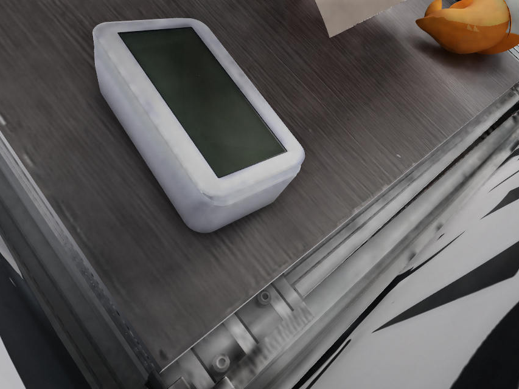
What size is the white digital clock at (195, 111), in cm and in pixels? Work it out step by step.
True size ≈ 13.6 cm
Edge pixels: (137, 20), (258, 209)
Size in pixels = √((258 - 137)² + (209 - 20)²) = 224 px
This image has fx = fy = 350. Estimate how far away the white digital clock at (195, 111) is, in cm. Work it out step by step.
Distance from the camera = focal length × true size / size in pixels = 350 × 13.6 / 224 = 21.2 cm
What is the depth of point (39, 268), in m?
0.236
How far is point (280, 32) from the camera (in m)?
0.356
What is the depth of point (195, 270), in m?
0.193
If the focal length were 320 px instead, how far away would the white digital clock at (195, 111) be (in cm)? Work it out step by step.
Distance from the camera = focal length × true size / size in pixels = 320 × 13.6 / 224 = 19.4 cm
